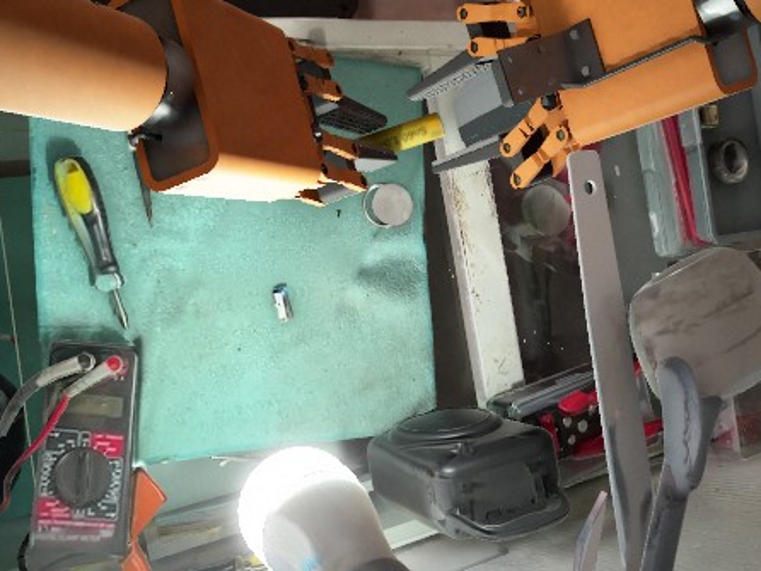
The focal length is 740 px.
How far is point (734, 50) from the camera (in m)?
0.33
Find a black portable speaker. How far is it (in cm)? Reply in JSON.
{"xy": [476, 455], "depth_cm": 53.6}
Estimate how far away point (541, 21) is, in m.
0.37
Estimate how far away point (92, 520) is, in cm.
49.7
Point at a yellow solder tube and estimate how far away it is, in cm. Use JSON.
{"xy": [410, 138], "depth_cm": 49.3}
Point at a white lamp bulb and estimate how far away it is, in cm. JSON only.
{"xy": [323, 513], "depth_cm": 31.0}
